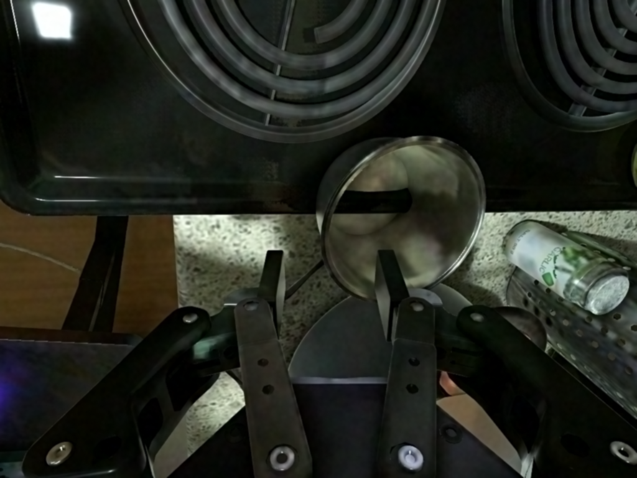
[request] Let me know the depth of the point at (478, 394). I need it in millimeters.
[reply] 123
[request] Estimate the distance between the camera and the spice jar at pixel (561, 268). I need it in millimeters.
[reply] 333
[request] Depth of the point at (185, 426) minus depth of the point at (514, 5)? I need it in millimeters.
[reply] 748
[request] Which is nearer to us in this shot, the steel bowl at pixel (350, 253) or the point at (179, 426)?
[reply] steel bowl at pixel (350, 253)
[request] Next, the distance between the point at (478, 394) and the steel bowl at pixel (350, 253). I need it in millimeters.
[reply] 152
